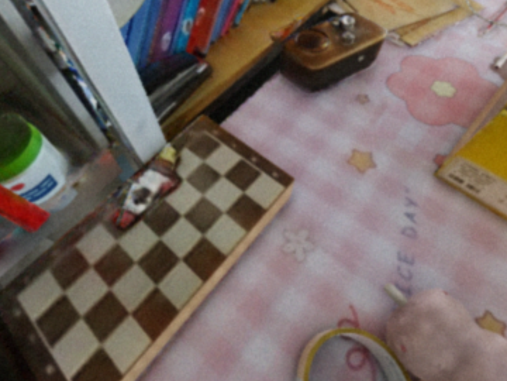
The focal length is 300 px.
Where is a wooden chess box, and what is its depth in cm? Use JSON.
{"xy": [86, 366], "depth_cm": 23.9}
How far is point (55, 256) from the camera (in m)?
0.289
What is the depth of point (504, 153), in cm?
28.0
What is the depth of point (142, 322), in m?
0.253
